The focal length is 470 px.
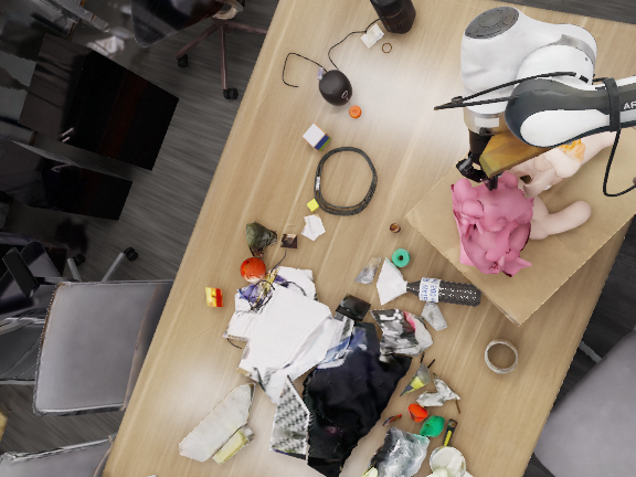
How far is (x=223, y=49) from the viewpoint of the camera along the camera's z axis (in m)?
2.380

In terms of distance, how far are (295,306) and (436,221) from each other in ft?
1.803

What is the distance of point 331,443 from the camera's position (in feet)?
4.336

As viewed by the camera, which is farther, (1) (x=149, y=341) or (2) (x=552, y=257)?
(1) (x=149, y=341)

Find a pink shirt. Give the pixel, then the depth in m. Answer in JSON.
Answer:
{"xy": [493, 228], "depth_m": 0.908}

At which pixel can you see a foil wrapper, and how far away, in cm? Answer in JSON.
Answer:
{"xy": [410, 329], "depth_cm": 132.0}

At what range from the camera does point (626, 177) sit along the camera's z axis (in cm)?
94.9

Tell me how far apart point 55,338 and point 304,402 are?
2.768 feet

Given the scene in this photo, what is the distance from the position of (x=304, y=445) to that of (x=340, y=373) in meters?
0.228

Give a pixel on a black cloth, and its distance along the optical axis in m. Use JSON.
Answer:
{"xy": [347, 400], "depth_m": 1.323}

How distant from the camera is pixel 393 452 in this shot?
124.9 centimetres

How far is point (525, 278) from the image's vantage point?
100.4 centimetres

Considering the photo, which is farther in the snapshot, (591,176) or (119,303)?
(119,303)

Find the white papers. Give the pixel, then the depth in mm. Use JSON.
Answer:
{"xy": [301, 341], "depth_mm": 1406}

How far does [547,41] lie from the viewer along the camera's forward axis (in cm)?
62.7

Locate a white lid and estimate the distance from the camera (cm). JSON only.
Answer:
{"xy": [455, 460], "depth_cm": 125.1}

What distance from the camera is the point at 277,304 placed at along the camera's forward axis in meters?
1.476

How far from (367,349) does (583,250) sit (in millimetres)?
622

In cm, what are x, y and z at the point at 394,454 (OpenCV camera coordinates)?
(20.3, 57.0, 124.7)

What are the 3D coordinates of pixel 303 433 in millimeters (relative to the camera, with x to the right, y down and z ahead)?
(-42, 556, 1350)

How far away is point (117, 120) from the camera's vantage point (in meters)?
2.322

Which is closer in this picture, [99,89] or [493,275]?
[493,275]
